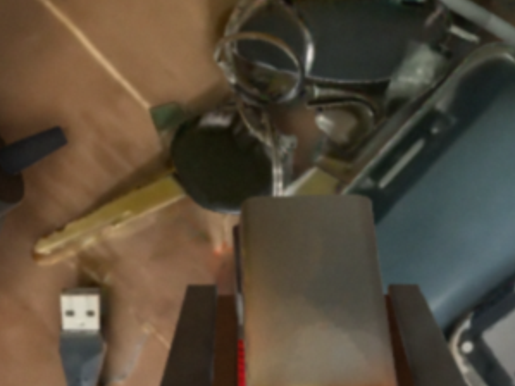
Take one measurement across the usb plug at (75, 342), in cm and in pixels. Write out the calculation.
True size ≈ 1.5 cm
Opposite edges: (58, 342), (106, 342)
Apparent size = 106 − 58 = 48 px
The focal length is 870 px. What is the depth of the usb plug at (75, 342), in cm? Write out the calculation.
Distance from the camera = focal length × true size ÷ apparent size = 870 × 1.5 ÷ 48 = 27.2 cm
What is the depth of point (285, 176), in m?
0.244
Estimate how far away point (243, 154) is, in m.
0.245
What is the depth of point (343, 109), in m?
0.253
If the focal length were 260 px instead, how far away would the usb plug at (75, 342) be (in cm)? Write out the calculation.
Distance from the camera = focal length × true size ÷ apparent size = 260 × 1.5 ÷ 48 = 8.1 cm
